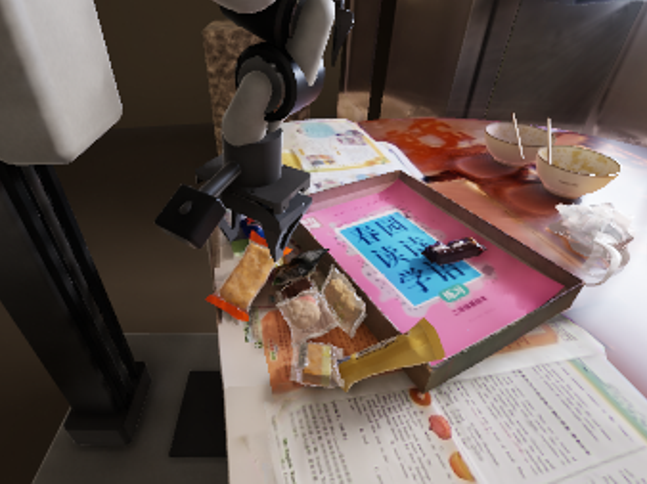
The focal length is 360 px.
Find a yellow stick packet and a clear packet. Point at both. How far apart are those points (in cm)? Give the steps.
Yellow stick packet: pixel (362, 362), depth ≈ 33.0 cm
Clear packet: pixel (305, 322), depth ≈ 37.1 cm
Gap in the image plane ≈ 5.6 cm
Depth gap = 37.1 - 33.0 = 4.1 cm
Distance = √(gap in the image plane² + depth gap²) = √(5.6² + 4.1²) = 6.9 cm
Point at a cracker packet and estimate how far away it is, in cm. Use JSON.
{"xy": [253, 263], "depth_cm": 43.2}
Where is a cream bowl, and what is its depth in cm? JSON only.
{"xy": [582, 165], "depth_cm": 64.5}
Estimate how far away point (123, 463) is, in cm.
77.0
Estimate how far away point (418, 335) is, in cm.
31.8
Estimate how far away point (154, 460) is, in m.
0.775
